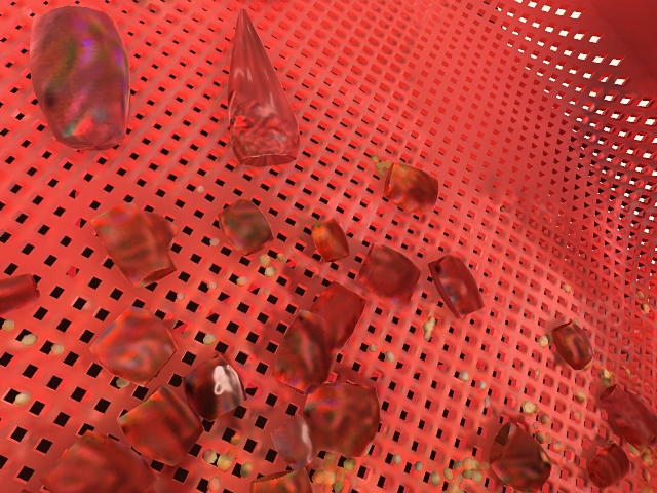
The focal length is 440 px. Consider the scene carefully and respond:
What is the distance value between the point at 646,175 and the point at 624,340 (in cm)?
7.5

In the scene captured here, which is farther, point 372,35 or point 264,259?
point 372,35

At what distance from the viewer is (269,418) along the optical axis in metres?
0.11

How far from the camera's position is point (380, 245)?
133mm

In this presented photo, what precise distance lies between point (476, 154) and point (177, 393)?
5.11 inches

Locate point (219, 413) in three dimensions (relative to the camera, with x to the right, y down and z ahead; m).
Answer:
(-0.026, 0.039, 0.104)

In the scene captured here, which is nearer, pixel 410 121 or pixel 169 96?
pixel 169 96

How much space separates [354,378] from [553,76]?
165 mm

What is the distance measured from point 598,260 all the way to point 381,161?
0.10 m

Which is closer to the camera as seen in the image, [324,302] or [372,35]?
[324,302]

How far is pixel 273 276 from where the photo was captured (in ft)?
0.41

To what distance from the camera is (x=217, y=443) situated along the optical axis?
10.7cm

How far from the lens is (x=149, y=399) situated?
0.330 feet

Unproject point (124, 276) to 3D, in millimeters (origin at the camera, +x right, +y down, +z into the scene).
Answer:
(-51, 8, 110)

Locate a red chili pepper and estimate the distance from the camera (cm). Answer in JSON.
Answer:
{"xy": [253, 144], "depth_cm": 12.7}

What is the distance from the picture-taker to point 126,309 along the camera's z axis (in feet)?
0.36

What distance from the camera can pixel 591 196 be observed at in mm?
182

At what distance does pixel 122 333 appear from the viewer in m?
0.10
